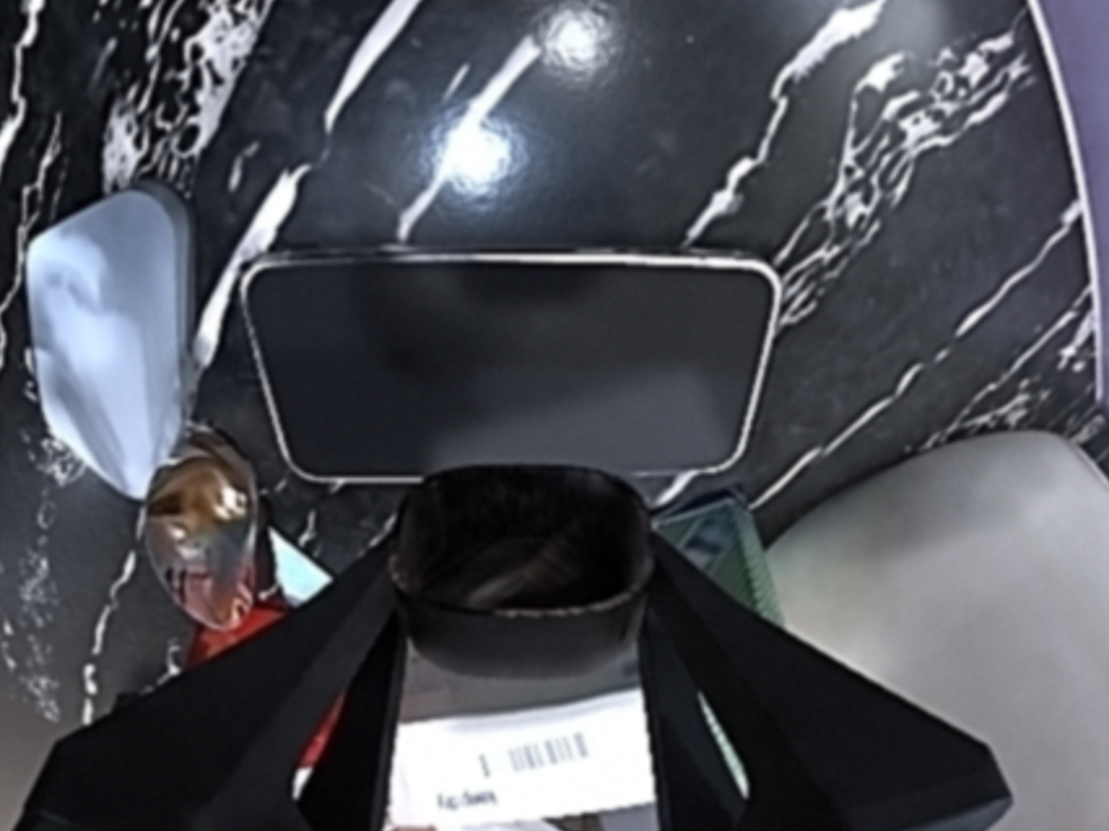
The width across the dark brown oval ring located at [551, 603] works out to forty-one millimetres.
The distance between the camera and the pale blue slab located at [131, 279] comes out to one hundred forty-one millimetres.
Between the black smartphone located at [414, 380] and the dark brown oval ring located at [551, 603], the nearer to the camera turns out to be the dark brown oval ring.
